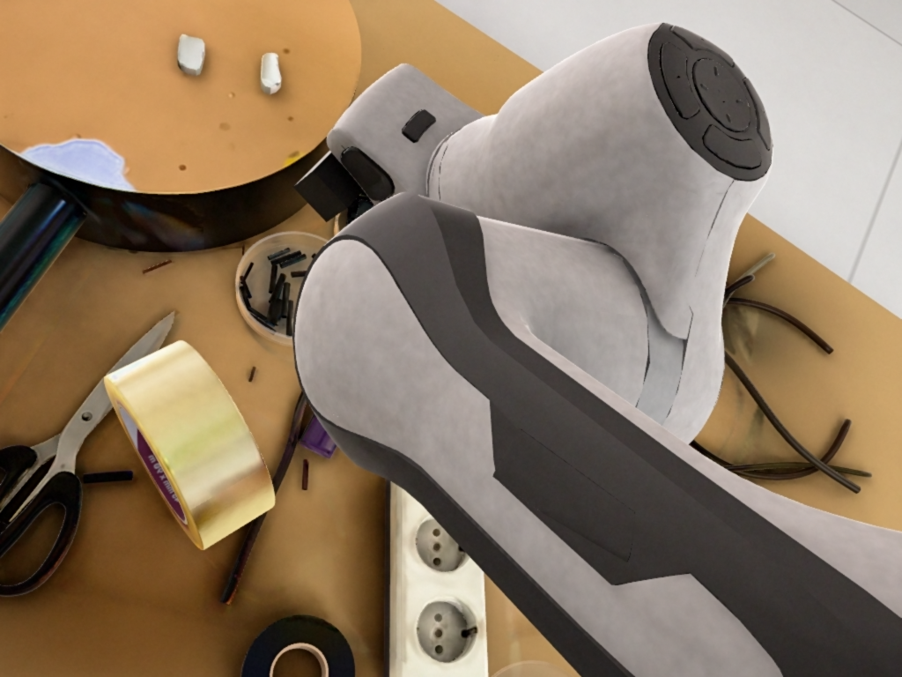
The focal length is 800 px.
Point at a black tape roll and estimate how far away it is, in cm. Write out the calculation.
Location: (269, 641)
Endpoints: (251, 645), (349, 645)
Size in the image = 349 − 251 = 98 px
True size ≈ 6.0 cm
Depth = focal length × true size ÷ size in the image = 800 × 6.0 ÷ 98 = 49.0 cm
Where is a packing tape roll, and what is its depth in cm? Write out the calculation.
Location: (193, 435)
Endpoints: (145, 357), (241, 526)
Size in the image = √((241 − 145)² + (526 − 357)²) = 194 px
True size ≈ 11.2 cm
Depth = focal length × true size ÷ size in the image = 800 × 11.2 ÷ 194 = 46.2 cm
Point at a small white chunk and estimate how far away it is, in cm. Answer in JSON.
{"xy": [268, 69], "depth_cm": 58.6}
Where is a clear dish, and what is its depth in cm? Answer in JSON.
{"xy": [264, 246], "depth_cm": 61.2}
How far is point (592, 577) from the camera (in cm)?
19.3
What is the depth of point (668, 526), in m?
0.180
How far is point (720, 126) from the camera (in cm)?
29.2
